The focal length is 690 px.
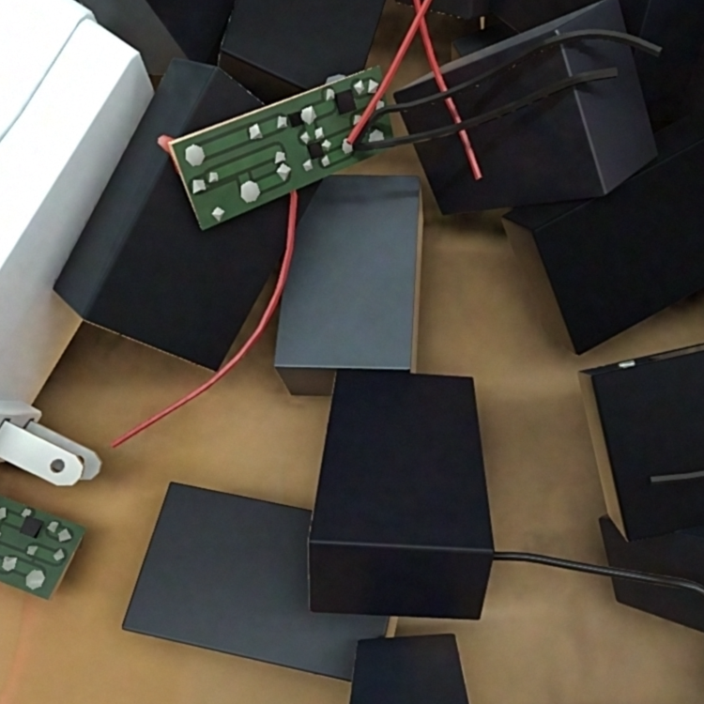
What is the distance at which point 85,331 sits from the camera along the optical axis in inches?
6.82

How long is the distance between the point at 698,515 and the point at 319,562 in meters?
0.061

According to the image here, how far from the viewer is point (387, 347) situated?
142 mm

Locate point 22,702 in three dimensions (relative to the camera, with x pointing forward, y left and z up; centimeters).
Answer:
(14.0, 6.5, -7.0)

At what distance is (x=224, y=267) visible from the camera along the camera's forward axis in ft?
0.438

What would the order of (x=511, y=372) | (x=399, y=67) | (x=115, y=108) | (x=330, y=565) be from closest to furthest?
1. (x=330, y=565)
2. (x=115, y=108)
3. (x=511, y=372)
4. (x=399, y=67)

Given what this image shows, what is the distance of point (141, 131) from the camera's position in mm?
131

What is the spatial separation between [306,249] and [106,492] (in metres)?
0.069

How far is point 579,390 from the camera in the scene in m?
0.150

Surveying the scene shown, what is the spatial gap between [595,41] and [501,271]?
0.194ft

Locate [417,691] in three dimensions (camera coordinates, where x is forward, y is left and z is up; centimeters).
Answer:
(9.5, -0.9, -4.9)

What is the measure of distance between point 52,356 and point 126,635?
60 millimetres

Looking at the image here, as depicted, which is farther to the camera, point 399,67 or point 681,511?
point 399,67

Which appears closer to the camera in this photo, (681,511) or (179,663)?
(681,511)

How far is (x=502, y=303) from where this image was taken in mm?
162

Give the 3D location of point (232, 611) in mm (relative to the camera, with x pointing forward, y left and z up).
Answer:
(124, 21, -47)

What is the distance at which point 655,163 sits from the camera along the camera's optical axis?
0.125 m

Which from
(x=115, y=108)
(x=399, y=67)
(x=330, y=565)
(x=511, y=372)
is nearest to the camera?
(x=330, y=565)

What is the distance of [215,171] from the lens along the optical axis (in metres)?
0.123

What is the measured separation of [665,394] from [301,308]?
76 millimetres

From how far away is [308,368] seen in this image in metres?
0.143

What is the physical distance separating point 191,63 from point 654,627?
13.5 centimetres
